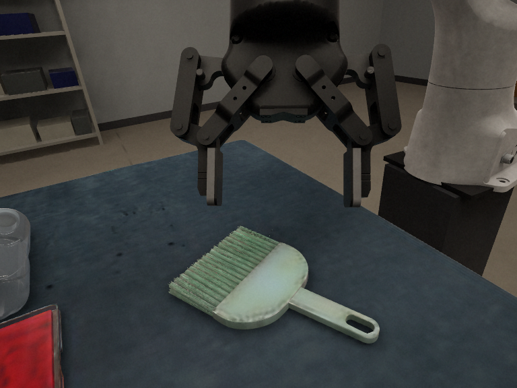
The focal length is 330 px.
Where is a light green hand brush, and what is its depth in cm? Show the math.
Pixel: (248, 291)
Edge pixels: (197, 261), (378, 334)
Size in pixels = sqrt((378 - 197)^2 + (334 - 261)^2) = 195 px
Actual size: about 19.4 cm
Distance from the camera = focal length * actual size / size in pixels = 330 * 19.4 / 195 = 32.8 cm
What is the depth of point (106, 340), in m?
0.293
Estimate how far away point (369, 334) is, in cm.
27.1
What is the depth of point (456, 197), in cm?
47.1
